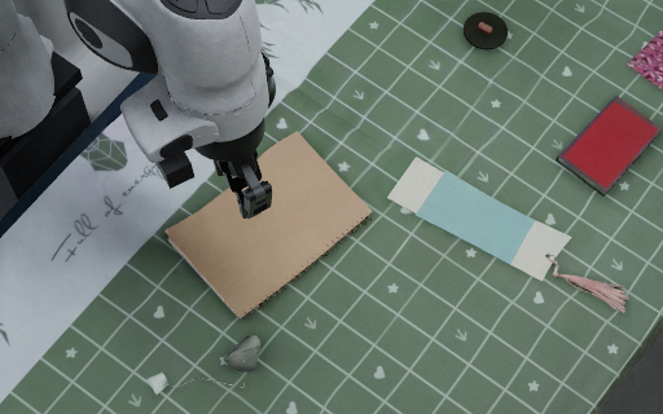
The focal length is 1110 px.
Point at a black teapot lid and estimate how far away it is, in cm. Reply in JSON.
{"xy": [484, 25], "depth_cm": 144.2}
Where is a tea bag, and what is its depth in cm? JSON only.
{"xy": [233, 357], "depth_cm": 121.9}
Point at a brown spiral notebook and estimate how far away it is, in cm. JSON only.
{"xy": [301, 224], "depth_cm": 131.0}
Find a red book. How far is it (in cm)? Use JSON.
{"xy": [592, 154], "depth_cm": 136.0}
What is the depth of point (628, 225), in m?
1.332
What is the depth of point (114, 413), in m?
1.211
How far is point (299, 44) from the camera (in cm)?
143.8
